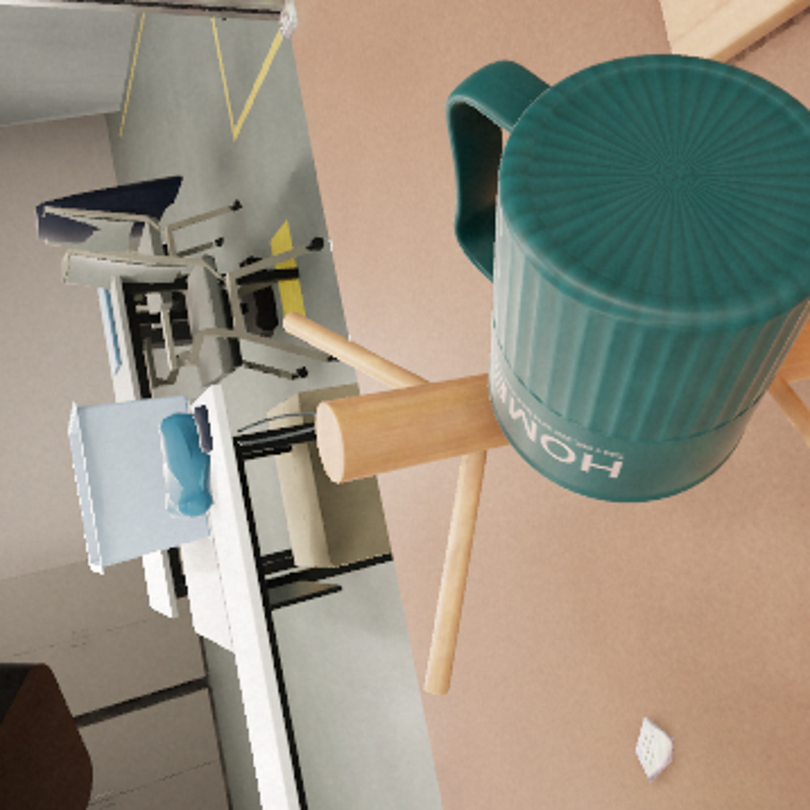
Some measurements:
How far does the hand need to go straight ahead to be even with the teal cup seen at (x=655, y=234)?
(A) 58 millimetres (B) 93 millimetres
(B) 93 millimetres
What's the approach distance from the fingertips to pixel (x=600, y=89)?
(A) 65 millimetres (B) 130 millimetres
(B) 130 millimetres
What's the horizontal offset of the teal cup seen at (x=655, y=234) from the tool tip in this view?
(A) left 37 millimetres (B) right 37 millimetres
(B) right 37 millimetres
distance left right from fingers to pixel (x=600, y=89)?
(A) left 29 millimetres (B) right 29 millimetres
(B) right 29 millimetres
